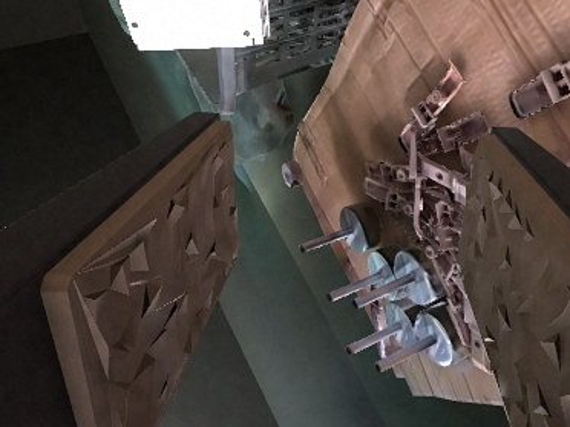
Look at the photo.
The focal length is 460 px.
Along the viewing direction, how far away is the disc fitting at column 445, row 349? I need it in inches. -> In this image, the depth of the disc fitting at column 445, row 349 is roughly 17.5 in.
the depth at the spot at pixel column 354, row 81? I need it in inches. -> The camera sees the spot at pixel column 354, row 81 at a depth of 19.3 in.
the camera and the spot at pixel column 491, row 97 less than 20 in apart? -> Yes
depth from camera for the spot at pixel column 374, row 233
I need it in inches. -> The spot at pixel column 374, row 233 appears at a camera distance of 21.1 in.
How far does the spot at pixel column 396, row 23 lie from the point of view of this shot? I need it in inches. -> Looking through the camera, the spot at pixel column 396, row 23 is about 15.5 in away.
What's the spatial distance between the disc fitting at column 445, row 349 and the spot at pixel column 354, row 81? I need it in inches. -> A straight line from the disc fitting at column 445, row 349 to the spot at pixel column 354, row 81 would be 11.5 in long.
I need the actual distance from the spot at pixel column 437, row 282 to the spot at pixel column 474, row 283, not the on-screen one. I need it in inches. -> Between the spot at pixel column 437, row 282 and the spot at pixel column 474, row 283, the distance is 15.6 in.
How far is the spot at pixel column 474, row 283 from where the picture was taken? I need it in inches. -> The camera is separated from the spot at pixel column 474, row 283 by 2.6 in.
